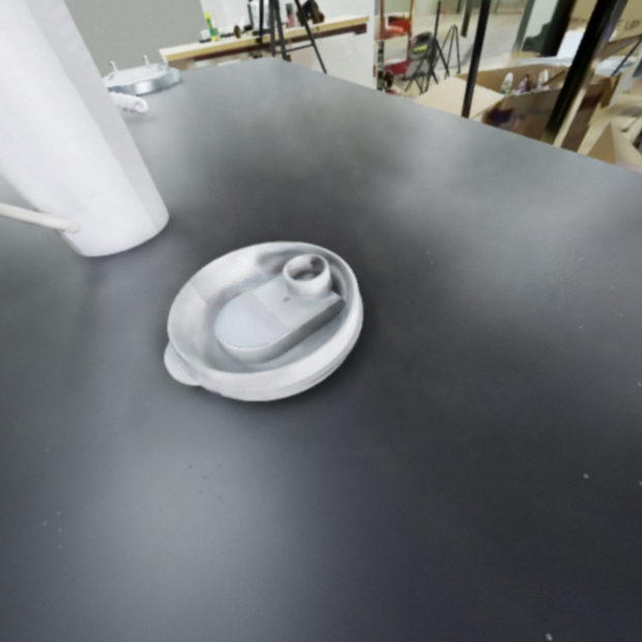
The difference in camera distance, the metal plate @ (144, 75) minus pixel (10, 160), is 0.494 metres.
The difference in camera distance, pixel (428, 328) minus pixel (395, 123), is -0.193 metres.
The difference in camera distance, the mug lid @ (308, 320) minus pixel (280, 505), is 0.039 metres.
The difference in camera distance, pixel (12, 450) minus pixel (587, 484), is 0.028 metres.
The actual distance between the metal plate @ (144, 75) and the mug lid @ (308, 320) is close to 0.842 metres.
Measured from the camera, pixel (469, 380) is 0.117 metres away.
